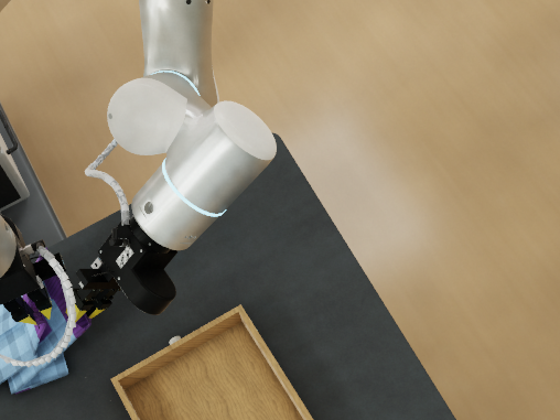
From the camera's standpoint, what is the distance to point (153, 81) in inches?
56.74

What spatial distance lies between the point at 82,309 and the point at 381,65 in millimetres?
1403

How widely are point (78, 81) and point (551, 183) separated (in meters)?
1.16

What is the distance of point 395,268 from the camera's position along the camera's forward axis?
2.48m

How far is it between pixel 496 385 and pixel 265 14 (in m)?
1.09

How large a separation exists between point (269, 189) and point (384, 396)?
1.200ft

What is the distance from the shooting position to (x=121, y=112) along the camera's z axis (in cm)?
143.8

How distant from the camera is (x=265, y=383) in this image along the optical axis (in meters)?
1.57

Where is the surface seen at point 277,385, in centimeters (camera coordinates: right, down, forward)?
(-0.5, 24.0, 156.8)

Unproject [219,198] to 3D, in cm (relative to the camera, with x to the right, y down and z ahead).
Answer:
(-7.5, -1.4, 140.8)

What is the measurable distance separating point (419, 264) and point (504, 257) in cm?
17.5

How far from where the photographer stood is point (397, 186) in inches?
101.35

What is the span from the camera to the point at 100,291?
4.985 ft

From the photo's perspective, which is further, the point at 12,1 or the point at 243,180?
the point at 12,1

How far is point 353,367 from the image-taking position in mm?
1574

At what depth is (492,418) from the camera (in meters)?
2.30

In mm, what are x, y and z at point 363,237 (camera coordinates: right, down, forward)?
(180, 60, 2523)

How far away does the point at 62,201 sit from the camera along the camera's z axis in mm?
2660

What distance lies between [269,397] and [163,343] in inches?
6.91
